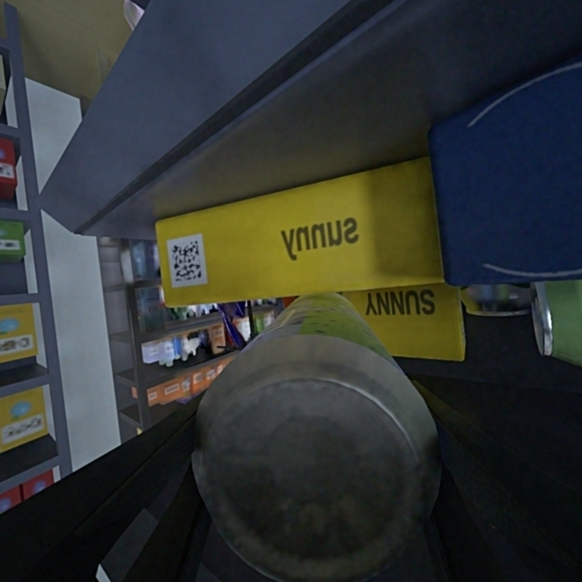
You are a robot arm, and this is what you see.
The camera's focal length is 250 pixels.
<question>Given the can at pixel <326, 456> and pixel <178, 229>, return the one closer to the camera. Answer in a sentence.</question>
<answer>Checking the can at pixel <326, 456> against pixel <178, 229>, the one with less depth is the can at pixel <326, 456>.</answer>
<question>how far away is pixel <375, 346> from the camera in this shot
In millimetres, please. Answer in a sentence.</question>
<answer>The camera sees pixel <375, 346> at a depth of 71 mm.</answer>
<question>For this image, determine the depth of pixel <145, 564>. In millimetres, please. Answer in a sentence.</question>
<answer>Judging by eye, pixel <145, 564> is 69 mm from the camera.</answer>
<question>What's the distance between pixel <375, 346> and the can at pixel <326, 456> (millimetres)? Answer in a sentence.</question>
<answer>Pixel <375, 346> and the can at pixel <326, 456> are 32 mm apart.</answer>
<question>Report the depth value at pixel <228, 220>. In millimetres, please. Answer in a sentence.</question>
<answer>The camera depth at pixel <228, 220> is 170 mm.</answer>
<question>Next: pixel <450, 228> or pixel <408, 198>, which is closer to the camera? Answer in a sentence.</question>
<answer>Of the two, pixel <450, 228> and pixel <408, 198>, the one nearest the camera is pixel <450, 228>.</answer>
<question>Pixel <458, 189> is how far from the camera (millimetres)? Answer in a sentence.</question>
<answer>In camera coordinates, pixel <458, 189> has a depth of 91 mm.</answer>
